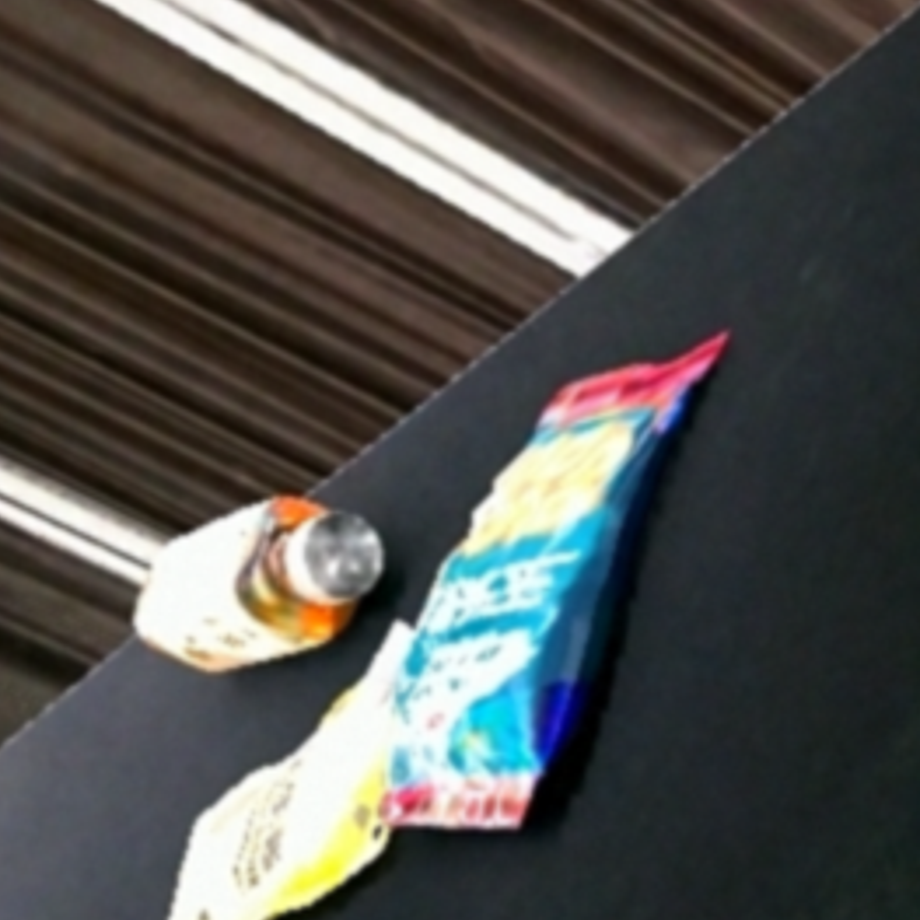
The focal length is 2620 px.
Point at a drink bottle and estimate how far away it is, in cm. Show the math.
Position in the image: (253, 599)
Endpoints: (218, 521), (262, 660)
Apparent size = √((262 - 218)² + (660 - 521)²) = 146 px
True size ≈ 6.9 cm
Depth = focal length · true size / apparent size = 2620 · 6.9 / 146 = 123.8 cm
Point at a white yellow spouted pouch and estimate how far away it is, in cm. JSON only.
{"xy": [229, 879], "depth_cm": 111.3}
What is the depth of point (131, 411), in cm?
204.6
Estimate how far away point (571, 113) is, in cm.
178.8
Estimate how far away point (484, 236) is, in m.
1.880
